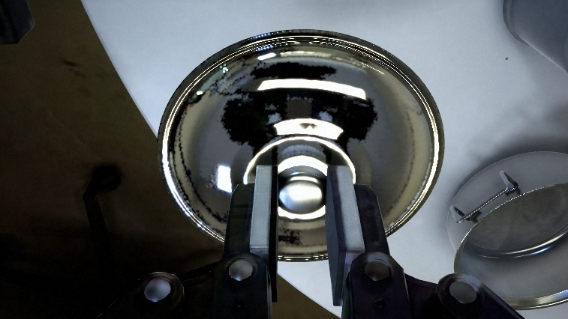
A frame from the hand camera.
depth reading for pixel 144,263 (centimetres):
138.7
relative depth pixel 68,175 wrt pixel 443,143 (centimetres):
104.1
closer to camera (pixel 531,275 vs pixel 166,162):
pixel 166,162
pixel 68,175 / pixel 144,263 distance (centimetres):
35.0
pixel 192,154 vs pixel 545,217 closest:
pixel 192,154
